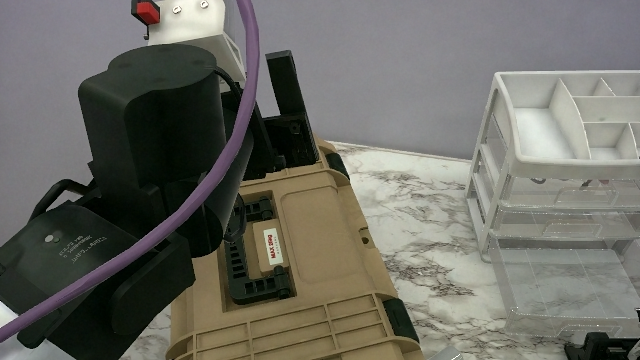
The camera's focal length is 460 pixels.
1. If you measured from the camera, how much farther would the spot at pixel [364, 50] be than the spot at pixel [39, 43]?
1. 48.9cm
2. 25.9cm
2
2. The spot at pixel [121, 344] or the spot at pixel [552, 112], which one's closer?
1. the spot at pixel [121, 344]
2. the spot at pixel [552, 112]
1
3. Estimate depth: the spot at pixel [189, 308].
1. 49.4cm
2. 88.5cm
1
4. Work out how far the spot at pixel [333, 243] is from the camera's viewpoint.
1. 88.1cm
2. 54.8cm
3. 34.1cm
2
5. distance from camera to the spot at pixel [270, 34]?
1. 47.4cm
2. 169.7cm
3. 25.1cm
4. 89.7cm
4
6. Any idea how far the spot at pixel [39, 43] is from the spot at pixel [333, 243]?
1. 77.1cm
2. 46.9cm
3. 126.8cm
2
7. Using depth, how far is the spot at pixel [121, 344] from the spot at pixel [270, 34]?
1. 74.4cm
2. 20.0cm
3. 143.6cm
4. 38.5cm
1
